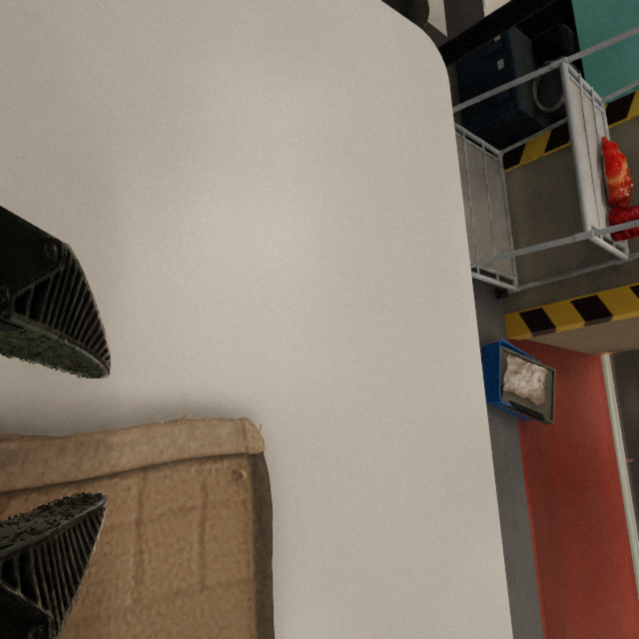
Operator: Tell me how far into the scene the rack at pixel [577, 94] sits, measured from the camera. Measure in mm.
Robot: 1750 mm
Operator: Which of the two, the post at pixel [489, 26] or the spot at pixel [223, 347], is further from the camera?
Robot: the post at pixel [489, 26]
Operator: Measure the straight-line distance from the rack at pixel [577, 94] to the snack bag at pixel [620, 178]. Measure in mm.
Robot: 282 mm
